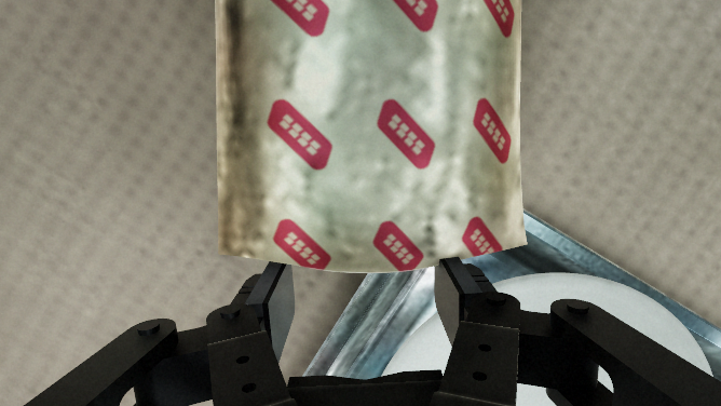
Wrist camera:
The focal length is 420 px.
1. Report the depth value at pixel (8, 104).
8.1 inches
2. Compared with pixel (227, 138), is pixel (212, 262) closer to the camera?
No
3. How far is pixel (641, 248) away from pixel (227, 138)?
8.5 inches
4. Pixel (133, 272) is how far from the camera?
8.7 inches
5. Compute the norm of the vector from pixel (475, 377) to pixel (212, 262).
6.9 inches
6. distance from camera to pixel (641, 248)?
8.8 inches
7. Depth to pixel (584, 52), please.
8.0 inches
